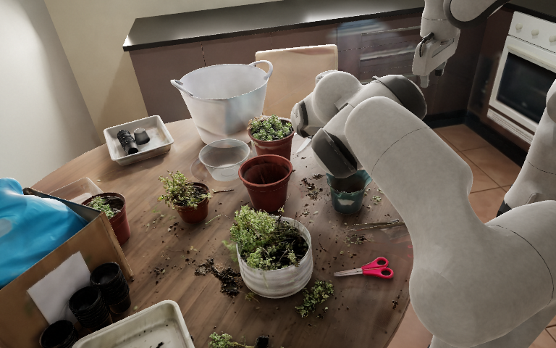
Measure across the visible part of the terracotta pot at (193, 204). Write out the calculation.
Physical span ≈ 14.1 cm
Edges: (162, 186), (208, 210)
Span in the image = √((208 - 162)² + (210 - 186)²) = 52 px
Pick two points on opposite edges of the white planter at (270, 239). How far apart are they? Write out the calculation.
Physical span ≈ 20.6 cm
Edges: (260, 209), (289, 295)
Span in the image = √((289 - 260)² + (295 - 209)²) = 91 px
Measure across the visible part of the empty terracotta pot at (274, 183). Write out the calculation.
Physical span ≈ 12.2 cm
Edges: (242, 183), (287, 183)
Span in the image = 287 - 242 = 45 px
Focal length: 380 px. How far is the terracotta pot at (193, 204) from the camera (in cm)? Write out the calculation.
Depth = focal length · physical span / span in the image = 380 · 14.1 / 52 = 103.0 cm
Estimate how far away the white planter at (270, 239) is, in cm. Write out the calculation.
Depth = focal length · physical span / span in the image = 380 · 20.6 / 91 = 86.0 cm
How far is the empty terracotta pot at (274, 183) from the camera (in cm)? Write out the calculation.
Depth = focal length · physical span / span in the image = 380 · 12.2 / 45 = 103.0 cm
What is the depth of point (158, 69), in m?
2.19
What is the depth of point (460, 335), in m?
0.39
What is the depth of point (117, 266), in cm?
81.3
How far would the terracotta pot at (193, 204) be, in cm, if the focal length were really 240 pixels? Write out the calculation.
Depth = focal length · physical span / span in the image = 240 · 14.1 / 52 = 65.1 cm
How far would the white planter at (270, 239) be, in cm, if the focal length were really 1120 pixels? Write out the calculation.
Depth = focal length · physical span / span in the image = 1120 · 20.6 / 91 = 253.5 cm
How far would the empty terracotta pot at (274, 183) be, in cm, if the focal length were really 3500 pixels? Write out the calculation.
Depth = focal length · physical span / span in the image = 3500 · 12.2 / 45 = 948.9 cm
